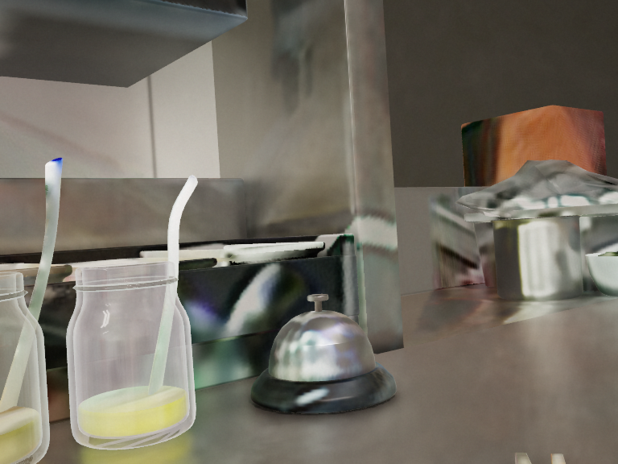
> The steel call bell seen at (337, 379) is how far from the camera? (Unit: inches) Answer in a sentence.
The range from the camera to the steel call bell seen at (337, 379) is 12.9 inches.
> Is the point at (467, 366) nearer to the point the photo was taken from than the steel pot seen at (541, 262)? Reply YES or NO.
YES.
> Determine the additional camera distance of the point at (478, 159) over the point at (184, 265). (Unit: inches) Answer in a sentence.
The extra depth of the point at (478, 159) over the point at (184, 265) is 34.6 inches.
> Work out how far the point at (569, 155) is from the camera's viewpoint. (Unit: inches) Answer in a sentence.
The distance from the camera to the point at (569, 155) is 45.3 inches.
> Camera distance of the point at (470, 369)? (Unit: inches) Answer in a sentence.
The range from the camera to the point at (470, 369) is 15.5 inches.
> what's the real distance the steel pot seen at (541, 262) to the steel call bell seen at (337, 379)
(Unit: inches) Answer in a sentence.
Going straight from the steel pot seen at (541, 262) to the steel call bell seen at (337, 379) covers 23.5 inches.
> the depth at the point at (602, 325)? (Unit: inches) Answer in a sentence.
Seen from the camera, the point at (602, 325) lies at a depth of 20.2 inches.
